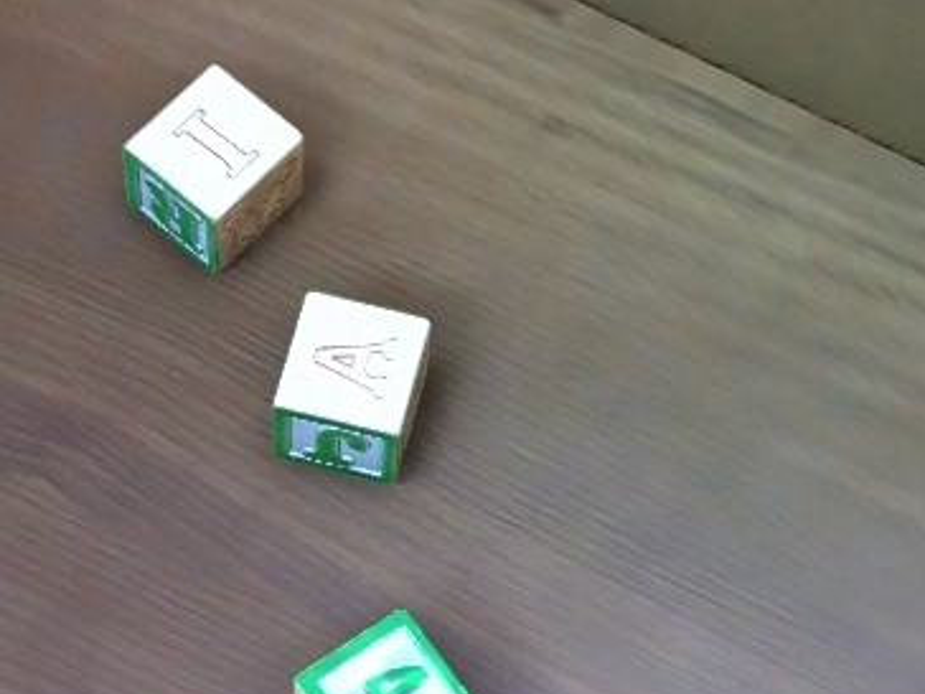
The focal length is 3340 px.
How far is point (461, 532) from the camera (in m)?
0.777
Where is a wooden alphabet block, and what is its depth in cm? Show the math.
Location: (321, 418)
Edge pixels: (329, 469), (370, 305)
Size in pixels = sqrt((370 - 329)**2 + (469 - 305)**2) = 169 px
True size ~ 4.1 cm
Depth = focal length * true size / size in pixels = 3340 * 4.1 / 169 = 81.0 cm
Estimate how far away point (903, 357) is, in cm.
81.3
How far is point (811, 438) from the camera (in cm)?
80.0
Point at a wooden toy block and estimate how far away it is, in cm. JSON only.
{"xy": [367, 687], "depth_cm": 72.6}
